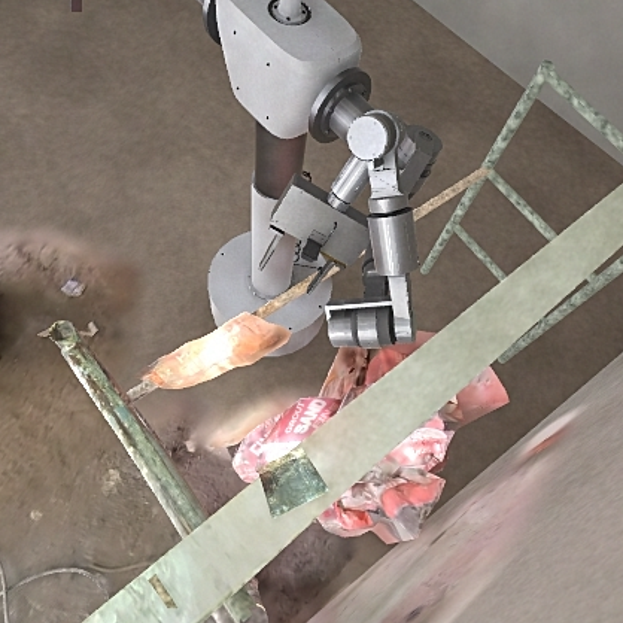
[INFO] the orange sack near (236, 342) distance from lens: 139.4 centimeters
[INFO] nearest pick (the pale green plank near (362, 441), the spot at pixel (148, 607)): the spot at pixel (148, 607)
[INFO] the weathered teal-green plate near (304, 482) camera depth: 81.9 centimeters
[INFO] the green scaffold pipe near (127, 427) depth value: 87.9 centimeters
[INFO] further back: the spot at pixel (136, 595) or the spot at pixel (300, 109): the spot at pixel (300, 109)
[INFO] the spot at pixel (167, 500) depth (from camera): 83.2 centimeters
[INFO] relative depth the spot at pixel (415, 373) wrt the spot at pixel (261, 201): -60.4 centimeters
